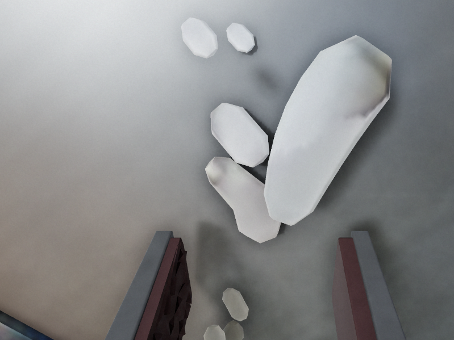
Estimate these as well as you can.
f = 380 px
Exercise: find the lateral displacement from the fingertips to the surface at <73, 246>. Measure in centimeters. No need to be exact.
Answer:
About 5 centimeters left, I think.
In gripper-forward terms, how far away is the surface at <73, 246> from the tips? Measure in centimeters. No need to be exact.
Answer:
1 centimeter forward.
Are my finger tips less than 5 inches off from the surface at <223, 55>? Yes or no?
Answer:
yes
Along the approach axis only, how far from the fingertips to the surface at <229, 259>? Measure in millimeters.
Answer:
About 12 millimeters along the axis.
